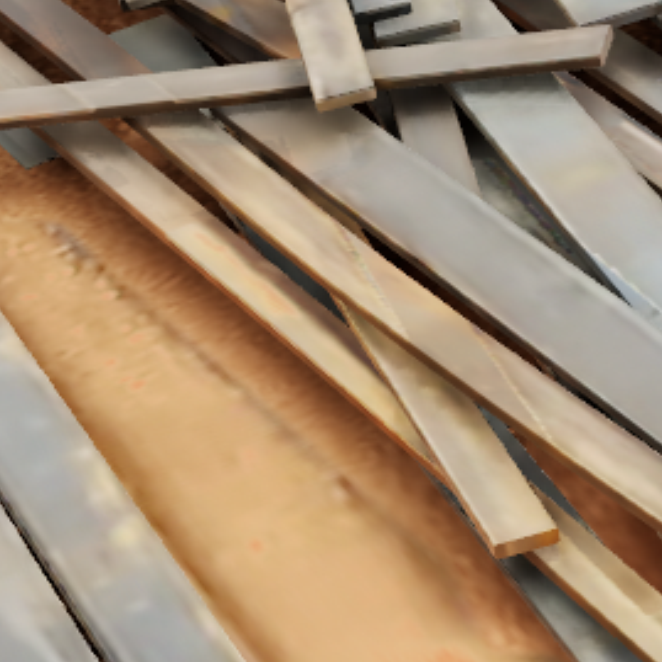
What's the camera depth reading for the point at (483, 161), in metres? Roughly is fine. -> 1.6 meters
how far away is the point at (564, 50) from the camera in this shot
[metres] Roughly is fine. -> 1.6 meters
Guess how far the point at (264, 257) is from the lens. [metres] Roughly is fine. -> 1.6 meters
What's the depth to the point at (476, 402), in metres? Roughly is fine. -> 1.4 meters
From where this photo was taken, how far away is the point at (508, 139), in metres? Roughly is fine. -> 1.6 meters
